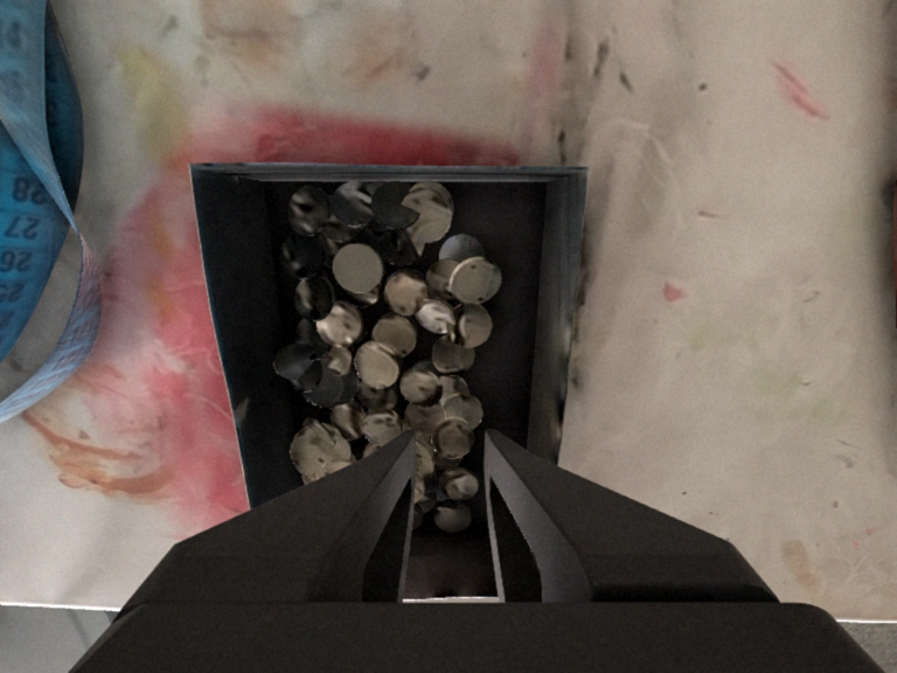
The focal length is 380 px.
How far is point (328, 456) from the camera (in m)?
0.13
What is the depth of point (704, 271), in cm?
11.3
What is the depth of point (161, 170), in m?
0.11
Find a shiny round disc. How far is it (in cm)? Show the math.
Pixel: (457, 431)
Opposite edges: (431, 436), (473, 436)
Span in the image = 473 - 431 = 42 px
Actual span ≈ 1.4 cm
Depth = focal length · actual span / span in the image = 380 · 1.4 / 42 = 12.7 cm
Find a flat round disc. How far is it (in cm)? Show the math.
Pixel: (368, 271)
Opposite edges: (357, 243), (357, 293)
Span in the image = 293 - 243 = 50 px
Actual span ≈ 1.4 cm
Depth = focal length · actual span / span in the image = 380 · 1.4 / 50 = 10.6 cm
